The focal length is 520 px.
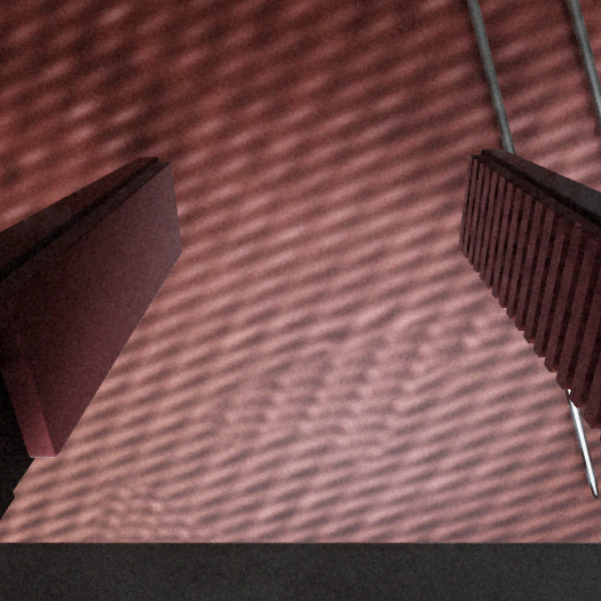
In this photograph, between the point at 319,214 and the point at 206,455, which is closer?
the point at 319,214

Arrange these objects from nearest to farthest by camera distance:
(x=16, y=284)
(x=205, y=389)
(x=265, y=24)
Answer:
1. (x=16, y=284)
2. (x=265, y=24)
3. (x=205, y=389)

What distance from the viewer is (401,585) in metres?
0.02

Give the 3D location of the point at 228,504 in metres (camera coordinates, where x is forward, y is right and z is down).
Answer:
(0.167, -0.023, 0.065)

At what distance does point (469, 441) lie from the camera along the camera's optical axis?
0.15 meters

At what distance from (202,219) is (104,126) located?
0.04 metres

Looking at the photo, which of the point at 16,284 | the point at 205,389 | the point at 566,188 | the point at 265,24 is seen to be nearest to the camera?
the point at 16,284

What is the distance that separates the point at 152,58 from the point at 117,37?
0.034ft

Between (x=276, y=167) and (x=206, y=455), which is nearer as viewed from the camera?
(x=276, y=167)

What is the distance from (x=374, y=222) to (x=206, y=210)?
4.6cm

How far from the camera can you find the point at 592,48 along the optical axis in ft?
0.41

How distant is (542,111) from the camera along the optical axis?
0.428ft

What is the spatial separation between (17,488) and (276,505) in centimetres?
8.6

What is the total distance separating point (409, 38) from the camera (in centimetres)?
12.9

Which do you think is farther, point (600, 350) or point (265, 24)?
point (265, 24)

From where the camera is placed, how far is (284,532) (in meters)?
0.17

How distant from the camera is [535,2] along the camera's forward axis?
12.5 cm

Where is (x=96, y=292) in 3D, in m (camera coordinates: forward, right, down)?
(0.074, -0.029, -0.001)

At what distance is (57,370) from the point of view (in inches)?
2.44

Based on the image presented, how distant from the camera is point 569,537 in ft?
0.53

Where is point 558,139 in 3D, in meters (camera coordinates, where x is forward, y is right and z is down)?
(0.132, 0.065, -0.040)

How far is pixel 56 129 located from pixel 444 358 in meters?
0.12

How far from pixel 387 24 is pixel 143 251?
3.30 inches
